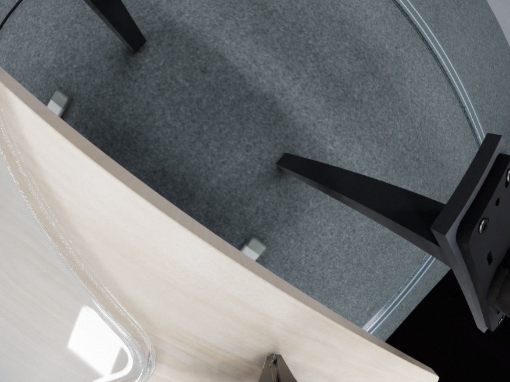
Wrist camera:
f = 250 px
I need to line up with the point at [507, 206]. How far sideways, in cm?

Roughly 14.6cm to the right for the point at [507, 206].

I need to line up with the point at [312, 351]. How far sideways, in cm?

Roughly 2.1cm to the right for the point at [312, 351].

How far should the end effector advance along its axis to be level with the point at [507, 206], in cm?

1.1cm in the pointing direction.

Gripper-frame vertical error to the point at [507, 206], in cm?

The TCP, moving up or down in the gripper frame to center on the point at [507, 206], needs to go 8.5cm up.

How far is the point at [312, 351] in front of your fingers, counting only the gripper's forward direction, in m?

Looks like 0.009m.

